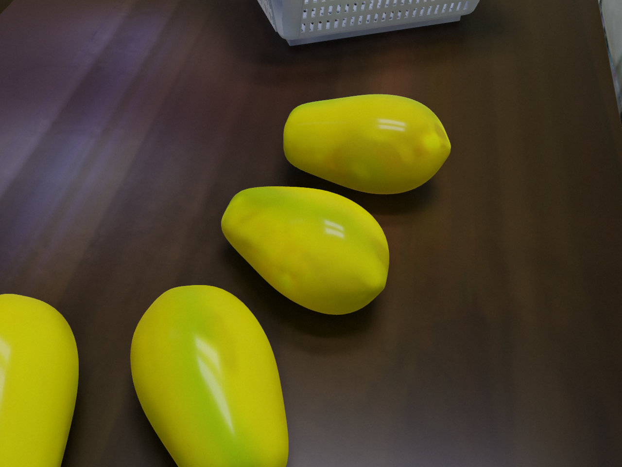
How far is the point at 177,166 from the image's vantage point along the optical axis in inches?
19.15

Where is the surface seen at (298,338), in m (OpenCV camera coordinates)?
(-0.007, 0.060, 0.386)

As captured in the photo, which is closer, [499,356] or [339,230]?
[339,230]

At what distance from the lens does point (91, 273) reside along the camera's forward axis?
1.360ft

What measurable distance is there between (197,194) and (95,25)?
254mm

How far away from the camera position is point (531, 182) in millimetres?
486

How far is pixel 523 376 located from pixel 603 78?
13.01 inches

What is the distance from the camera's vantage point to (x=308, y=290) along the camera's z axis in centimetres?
36.1

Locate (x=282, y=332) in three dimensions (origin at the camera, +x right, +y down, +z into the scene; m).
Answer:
(-0.017, 0.057, 0.388)

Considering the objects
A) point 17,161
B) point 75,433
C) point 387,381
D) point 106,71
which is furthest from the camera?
point 106,71

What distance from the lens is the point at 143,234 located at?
438 millimetres

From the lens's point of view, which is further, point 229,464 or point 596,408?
point 596,408

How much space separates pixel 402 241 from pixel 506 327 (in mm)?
88

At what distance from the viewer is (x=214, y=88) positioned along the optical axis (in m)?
0.56

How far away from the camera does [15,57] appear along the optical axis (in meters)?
0.58

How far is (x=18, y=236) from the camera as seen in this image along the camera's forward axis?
0.43 m

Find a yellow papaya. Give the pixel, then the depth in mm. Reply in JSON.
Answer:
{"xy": [331, 139], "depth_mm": 434}

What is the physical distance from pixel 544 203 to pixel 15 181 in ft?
1.21
